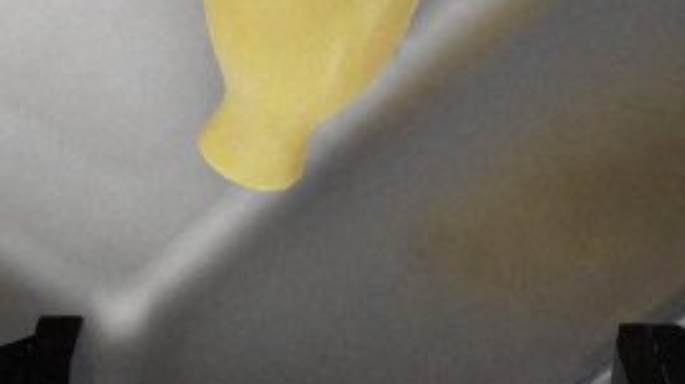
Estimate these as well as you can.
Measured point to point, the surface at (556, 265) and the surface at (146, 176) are 8 cm apart.
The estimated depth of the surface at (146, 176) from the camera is 23 cm.
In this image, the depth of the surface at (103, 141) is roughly 22 cm.
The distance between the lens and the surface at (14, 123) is 22 cm.
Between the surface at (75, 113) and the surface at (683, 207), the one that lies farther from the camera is the surface at (75, 113).
